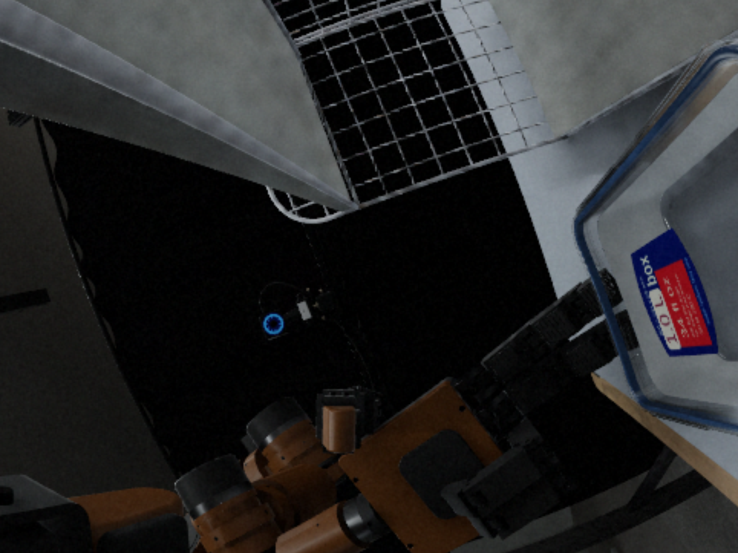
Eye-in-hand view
Range to the spot at pixel (276, 391) in m? Format: JSON
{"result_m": 1.490}

Am I right that the spot at pixel (241, 132) is closer to the camera than the spot at pixel (611, 518), or not? Format: JSON
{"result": true}

Which lies at a shorter distance from the camera: the spot at pixel (553, 181) or the spot at pixel (484, 206)? Format: JSON
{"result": "spot at pixel (553, 181)"}

What's the depth to the spot at pixel (256, 75) in m? Format: JSON
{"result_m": 0.150}

Tell me the distance between the camera and the spot at pixel (127, 351). Use m. Format: JSON
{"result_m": 1.505}

